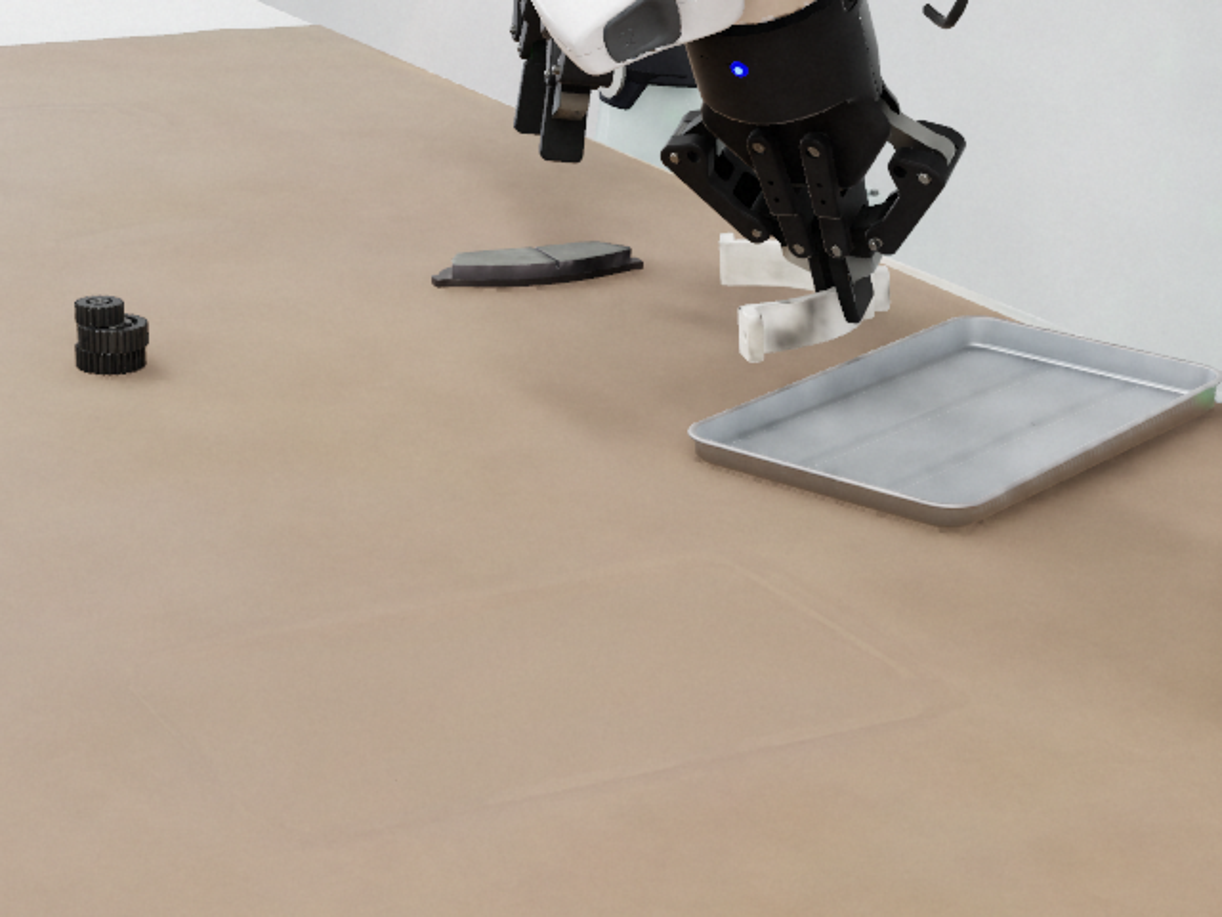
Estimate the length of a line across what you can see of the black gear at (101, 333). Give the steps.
Real span ≈ 3.3 cm
Edges: (76, 333), (148, 333)
Span in the image = 148 - 76 = 72 px
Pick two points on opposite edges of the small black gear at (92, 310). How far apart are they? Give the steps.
Real span ≈ 2.2 cm
Edges: (74, 310), (124, 310)
Span in the image = 124 - 74 = 50 px
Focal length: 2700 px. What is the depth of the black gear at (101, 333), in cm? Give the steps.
Depth = focal length × real span / span in the image = 2700 × 3.3 / 72 = 123.8 cm
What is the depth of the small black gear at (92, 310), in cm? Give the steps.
Depth = focal length × real span / span in the image = 2700 × 2.2 / 50 = 118.8 cm
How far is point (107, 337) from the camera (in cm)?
123.6
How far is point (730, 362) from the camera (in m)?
1.292
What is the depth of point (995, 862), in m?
0.808
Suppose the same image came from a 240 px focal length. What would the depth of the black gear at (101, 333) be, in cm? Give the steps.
Depth = focal length × real span / span in the image = 240 × 3.3 / 72 = 11.0 cm
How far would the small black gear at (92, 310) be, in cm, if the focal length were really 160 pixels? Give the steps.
Depth = focal length × real span / span in the image = 160 × 2.2 / 50 = 7.0 cm
